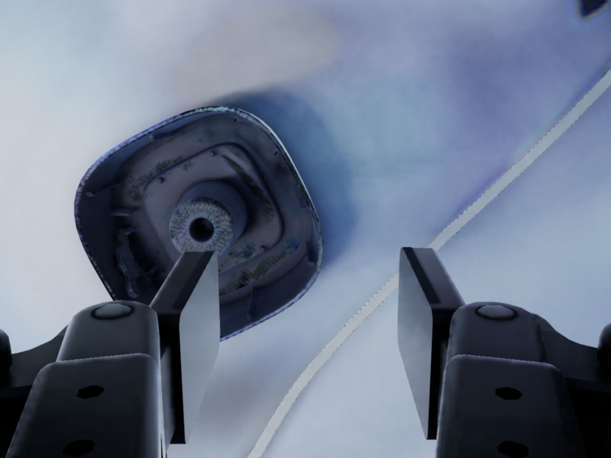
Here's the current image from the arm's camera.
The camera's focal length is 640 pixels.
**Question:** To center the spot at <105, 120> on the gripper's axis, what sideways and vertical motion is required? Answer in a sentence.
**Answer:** Shift 3.4 in left and 0.9 in up.

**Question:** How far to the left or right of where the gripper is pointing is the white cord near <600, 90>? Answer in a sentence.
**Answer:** It's 4.8 in right.

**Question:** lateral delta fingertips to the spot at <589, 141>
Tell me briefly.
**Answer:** Should be 4.7 in right.

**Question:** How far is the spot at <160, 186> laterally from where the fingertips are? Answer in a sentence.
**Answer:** It comes to 2.5 in left.

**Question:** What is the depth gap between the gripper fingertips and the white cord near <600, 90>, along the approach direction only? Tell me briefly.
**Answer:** Around 5.7 in to go.

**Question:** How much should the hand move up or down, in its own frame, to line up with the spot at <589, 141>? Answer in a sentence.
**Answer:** Shift 0.6 in up.

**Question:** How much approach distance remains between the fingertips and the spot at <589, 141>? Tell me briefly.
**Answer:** 5.8 in ahead.

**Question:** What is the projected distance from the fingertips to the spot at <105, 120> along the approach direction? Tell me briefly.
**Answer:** 5.5 in from the fingertips.

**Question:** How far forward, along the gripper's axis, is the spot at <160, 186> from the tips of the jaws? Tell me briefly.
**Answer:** Looks like 5.2 in.

